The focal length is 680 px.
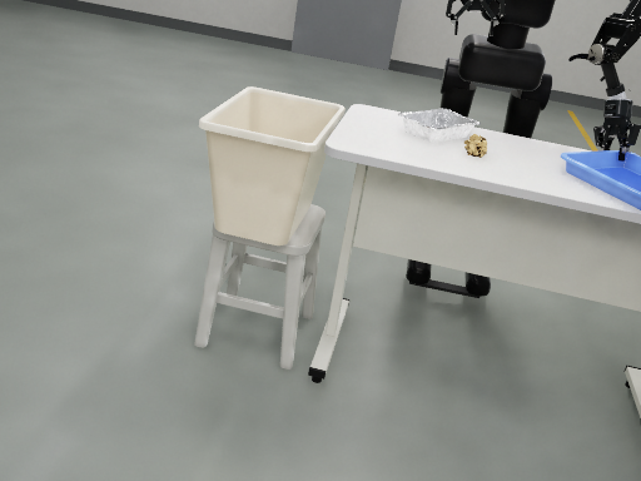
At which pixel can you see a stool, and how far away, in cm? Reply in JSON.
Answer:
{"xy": [296, 284], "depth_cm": 203.3}

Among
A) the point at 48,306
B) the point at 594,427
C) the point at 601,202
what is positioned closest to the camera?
the point at 601,202

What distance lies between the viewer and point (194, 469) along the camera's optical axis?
1723 mm

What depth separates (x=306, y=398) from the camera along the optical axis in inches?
79.93

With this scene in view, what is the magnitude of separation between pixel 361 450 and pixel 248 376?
0.424 meters

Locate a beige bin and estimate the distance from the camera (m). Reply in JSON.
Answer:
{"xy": [247, 145], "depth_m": 1.808}

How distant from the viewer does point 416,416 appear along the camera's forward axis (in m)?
2.035

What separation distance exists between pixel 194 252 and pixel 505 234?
128.6 centimetres

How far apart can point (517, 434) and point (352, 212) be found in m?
0.822

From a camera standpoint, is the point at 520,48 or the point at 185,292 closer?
the point at 520,48

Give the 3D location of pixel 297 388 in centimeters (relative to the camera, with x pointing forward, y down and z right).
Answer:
(206.6, 44.8, -7.0)

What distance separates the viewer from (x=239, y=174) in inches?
73.16

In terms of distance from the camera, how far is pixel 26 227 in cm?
270.6

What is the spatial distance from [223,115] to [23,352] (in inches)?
36.12

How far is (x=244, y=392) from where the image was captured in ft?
6.607

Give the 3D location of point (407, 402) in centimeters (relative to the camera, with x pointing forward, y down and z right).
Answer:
(208.6, 49.5, 26.5)

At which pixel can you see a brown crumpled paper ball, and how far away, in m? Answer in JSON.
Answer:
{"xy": [472, 147], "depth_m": 1.849}

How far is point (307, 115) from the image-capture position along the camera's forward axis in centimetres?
217.5

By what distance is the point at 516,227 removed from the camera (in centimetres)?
195.1

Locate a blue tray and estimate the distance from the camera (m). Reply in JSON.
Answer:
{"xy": [619, 175], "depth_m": 1.900}

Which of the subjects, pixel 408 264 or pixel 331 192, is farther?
pixel 331 192

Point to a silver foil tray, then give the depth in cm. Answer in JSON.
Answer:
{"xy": [452, 129], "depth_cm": 195.5}
